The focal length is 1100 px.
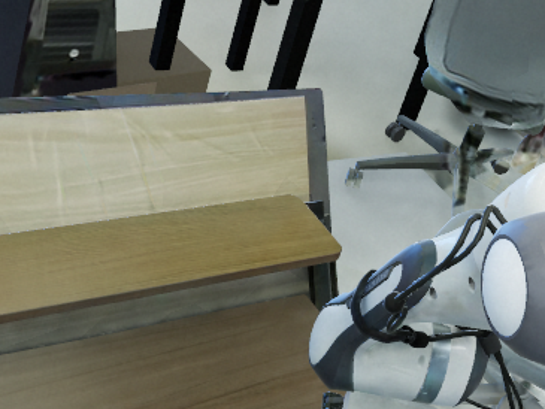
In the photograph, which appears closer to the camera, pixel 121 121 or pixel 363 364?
pixel 363 364

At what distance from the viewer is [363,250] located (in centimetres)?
309.2

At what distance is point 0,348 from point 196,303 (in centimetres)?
29.6

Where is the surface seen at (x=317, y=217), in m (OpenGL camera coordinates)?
(0.069, -0.020, -1.700)

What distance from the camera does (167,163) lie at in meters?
1.593

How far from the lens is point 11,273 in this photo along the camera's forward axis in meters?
1.398

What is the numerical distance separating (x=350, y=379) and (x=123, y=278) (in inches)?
17.43

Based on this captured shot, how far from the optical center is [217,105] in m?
1.638

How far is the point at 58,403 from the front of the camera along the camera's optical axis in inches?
55.75

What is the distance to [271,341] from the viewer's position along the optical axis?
1.613 meters

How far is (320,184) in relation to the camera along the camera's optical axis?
5.705 feet

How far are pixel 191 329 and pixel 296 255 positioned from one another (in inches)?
7.30

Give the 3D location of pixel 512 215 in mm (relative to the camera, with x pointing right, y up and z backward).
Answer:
(189, -9, -858)

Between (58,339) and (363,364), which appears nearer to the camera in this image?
(363,364)

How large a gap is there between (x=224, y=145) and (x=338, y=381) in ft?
2.019

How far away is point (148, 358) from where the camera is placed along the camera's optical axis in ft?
4.990

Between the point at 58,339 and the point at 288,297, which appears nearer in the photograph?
the point at 58,339
